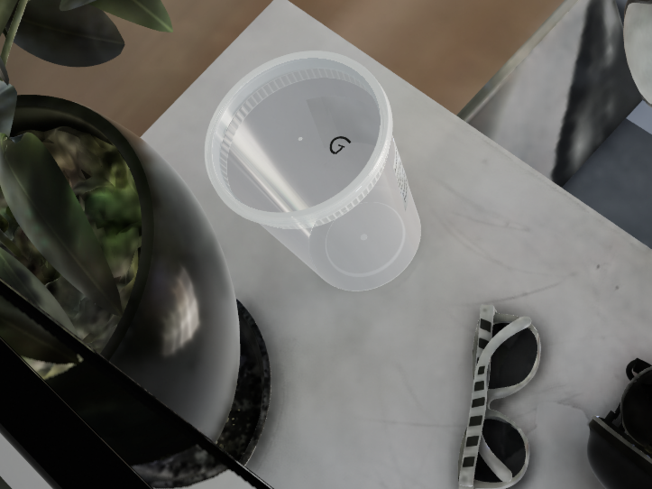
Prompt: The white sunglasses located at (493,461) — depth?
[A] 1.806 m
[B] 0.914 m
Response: [B]

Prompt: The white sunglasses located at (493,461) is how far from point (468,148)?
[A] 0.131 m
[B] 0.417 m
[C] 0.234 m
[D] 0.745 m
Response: [C]

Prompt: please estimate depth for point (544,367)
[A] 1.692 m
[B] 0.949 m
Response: [B]

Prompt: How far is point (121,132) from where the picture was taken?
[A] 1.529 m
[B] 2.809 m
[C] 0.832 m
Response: [C]

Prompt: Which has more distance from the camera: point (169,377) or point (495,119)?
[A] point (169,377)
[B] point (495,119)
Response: [B]

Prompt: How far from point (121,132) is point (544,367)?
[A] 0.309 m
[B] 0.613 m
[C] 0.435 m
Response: [A]

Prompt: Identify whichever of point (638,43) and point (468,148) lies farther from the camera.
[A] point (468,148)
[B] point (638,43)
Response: [A]

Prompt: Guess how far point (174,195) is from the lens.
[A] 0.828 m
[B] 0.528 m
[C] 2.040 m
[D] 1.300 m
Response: [A]

